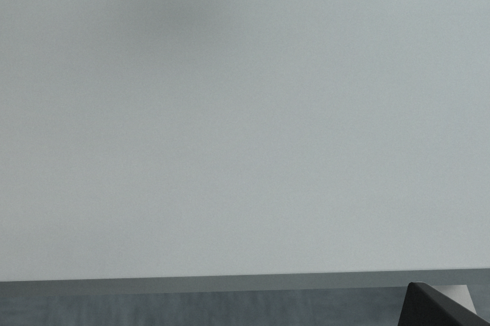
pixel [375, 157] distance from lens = 30.5 centimetres
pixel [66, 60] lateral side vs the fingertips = left
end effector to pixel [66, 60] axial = 25.3 centimetres
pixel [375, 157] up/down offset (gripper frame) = 6.8 centimetres down
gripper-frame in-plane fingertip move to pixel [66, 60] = 7.6 centimetres to the left, 4.0 centimetres down
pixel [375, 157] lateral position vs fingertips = 10.2 centimetres to the right
